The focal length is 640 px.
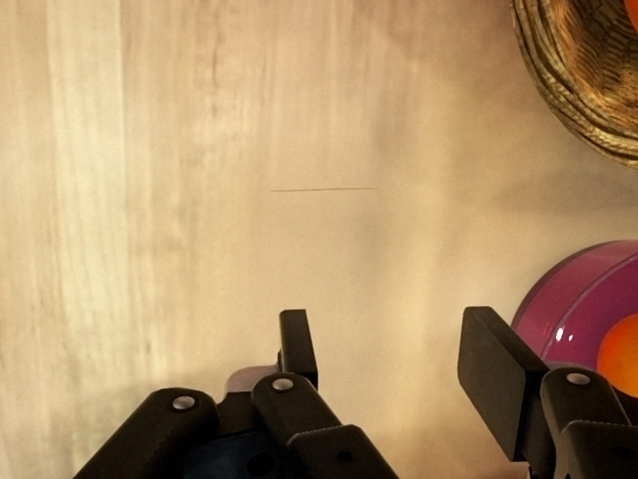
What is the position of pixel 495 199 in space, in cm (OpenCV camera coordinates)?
(7.5, -1.7, 28.8)

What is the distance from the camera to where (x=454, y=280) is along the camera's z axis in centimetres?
29.2

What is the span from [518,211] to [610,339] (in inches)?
2.78

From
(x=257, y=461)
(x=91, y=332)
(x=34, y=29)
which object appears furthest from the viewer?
(x=91, y=332)

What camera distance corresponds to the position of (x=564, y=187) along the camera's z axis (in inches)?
11.56

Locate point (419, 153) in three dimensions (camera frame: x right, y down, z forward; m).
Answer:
(0.041, -0.035, 0.275)

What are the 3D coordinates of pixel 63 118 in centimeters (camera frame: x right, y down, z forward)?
(-9.7, -4.6, 24.0)

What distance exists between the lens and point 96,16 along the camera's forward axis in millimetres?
236

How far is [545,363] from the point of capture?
0.450 feet

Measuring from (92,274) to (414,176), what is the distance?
140 millimetres

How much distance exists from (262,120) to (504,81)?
10.0 cm

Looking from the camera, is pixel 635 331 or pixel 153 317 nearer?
pixel 153 317

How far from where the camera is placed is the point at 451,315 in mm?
296

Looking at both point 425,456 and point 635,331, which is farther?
point 425,456

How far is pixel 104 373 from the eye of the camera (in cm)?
26.6

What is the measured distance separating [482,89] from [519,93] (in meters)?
0.016

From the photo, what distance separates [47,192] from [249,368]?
149mm

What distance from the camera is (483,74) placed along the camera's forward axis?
0.274 meters

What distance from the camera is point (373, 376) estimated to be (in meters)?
0.294

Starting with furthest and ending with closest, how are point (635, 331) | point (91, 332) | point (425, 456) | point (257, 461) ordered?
point (425, 456) → point (635, 331) → point (91, 332) → point (257, 461)

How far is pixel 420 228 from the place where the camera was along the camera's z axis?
0.928ft

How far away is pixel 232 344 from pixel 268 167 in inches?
3.06
